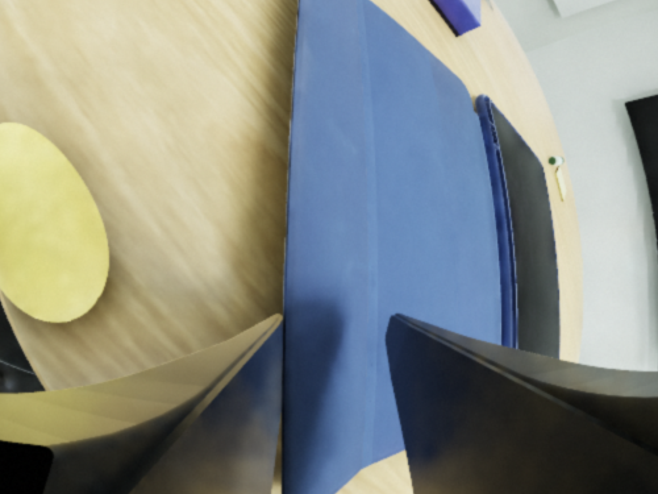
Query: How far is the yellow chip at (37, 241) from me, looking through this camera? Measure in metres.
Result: 0.061
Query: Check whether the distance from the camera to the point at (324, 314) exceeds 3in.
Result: yep
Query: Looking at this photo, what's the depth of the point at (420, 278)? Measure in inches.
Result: 6.3
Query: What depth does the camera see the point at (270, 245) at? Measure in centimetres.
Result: 11.3
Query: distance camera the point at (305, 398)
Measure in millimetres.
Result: 87
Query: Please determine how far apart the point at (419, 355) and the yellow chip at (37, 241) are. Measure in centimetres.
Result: 9.1
